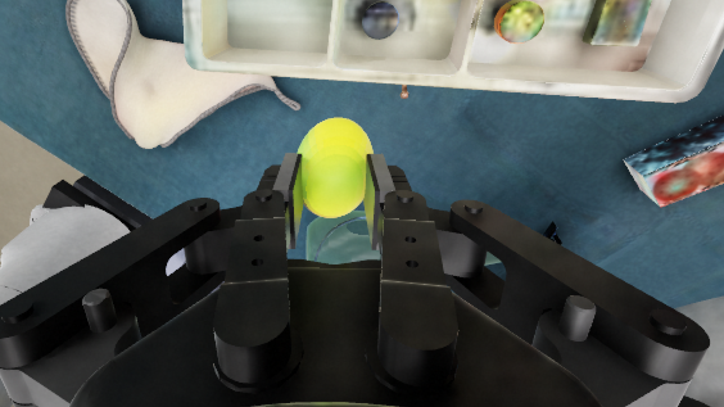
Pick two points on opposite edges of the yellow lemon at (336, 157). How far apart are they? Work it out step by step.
True size ≈ 3.9 cm
Endpoints: (332, 118), (342, 215)
Apparent size = √((342 − 332)² + (215 − 118)²) = 98 px
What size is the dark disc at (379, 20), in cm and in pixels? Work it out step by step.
True size ≈ 1.7 cm
Endpoints: (362, 20), (399, 20)
Apparent size = 399 − 362 = 37 px
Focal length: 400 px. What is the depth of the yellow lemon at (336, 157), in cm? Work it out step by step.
Distance = focal length × true size ÷ apparent size = 400 × 3.9 ÷ 98 = 15.9 cm
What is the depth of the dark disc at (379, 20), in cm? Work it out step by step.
Distance = focal length × true size ÷ apparent size = 400 × 1.7 ÷ 37 = 18.4 cm
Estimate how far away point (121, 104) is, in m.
0.437
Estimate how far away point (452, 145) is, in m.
0.437
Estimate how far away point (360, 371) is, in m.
0.064
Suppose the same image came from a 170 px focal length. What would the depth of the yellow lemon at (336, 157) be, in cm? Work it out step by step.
Distance = focal length × true size ÷ apparent size = 170 × 3.9 ÷ 98 = 6.8 cm
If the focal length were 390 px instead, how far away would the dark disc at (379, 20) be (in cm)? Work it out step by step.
Distance = focal length × true size ÷ apparent size = 390 × 1.7 ÷ 37 = 17.9 cm
